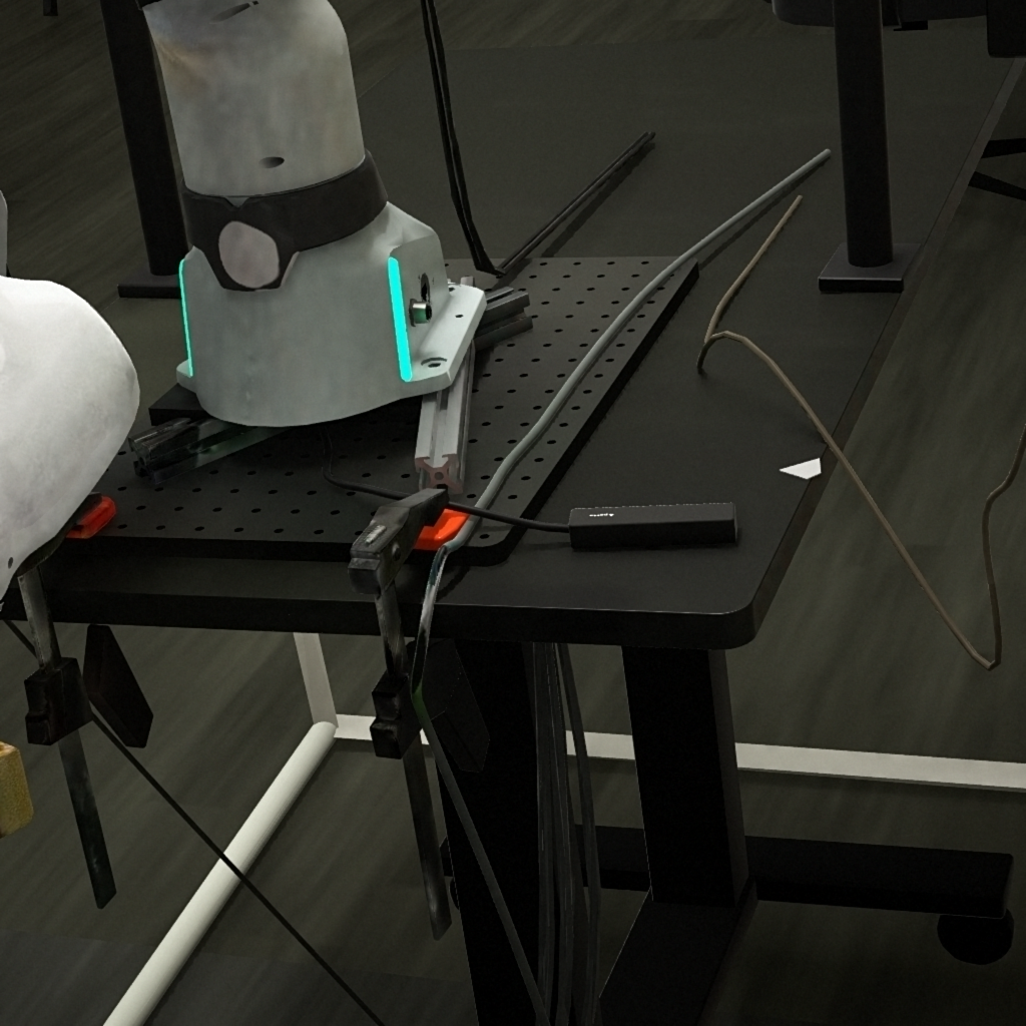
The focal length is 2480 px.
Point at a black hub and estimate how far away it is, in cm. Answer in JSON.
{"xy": [582, 532], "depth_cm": 138.8}
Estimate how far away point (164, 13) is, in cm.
144.2
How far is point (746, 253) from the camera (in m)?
1.795
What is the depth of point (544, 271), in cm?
178.0
